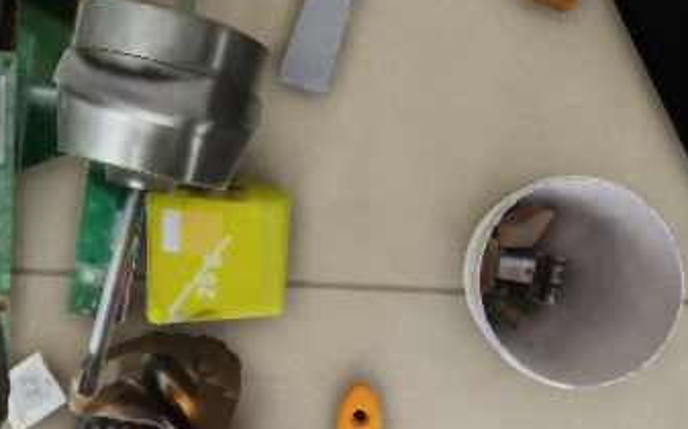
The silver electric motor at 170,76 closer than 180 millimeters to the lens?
no
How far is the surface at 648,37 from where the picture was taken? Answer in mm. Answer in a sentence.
The surface at 648,37 has a depth from the camera of 363 millimeters.
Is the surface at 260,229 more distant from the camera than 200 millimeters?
yes
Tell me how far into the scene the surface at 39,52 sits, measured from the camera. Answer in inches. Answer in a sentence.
The estimated depth of the surface at 39,52 from the camera is 13.8 inches.
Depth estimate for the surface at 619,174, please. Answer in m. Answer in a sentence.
The surface at 619,174 has a depth from the camera of 0.373 meters.
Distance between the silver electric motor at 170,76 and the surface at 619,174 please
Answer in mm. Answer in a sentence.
The direct distance between the silver electric motor at 170,76 and the surface at 619,174 works out to 206 millimeters.
